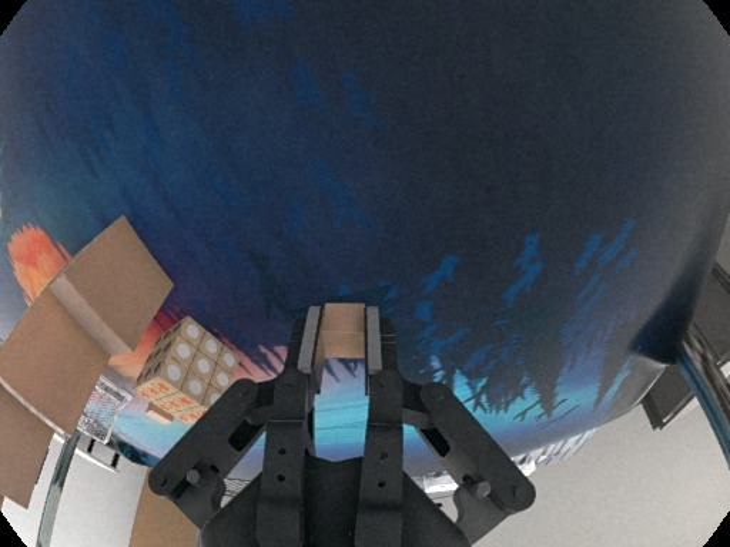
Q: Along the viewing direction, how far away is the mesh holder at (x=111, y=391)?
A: 10.1 inches.
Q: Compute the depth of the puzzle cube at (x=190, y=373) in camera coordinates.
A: 6.8 inches.
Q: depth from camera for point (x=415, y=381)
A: 9.5 inches.
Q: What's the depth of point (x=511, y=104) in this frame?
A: 4.3 inches.
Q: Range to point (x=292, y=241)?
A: 6.2 inches.
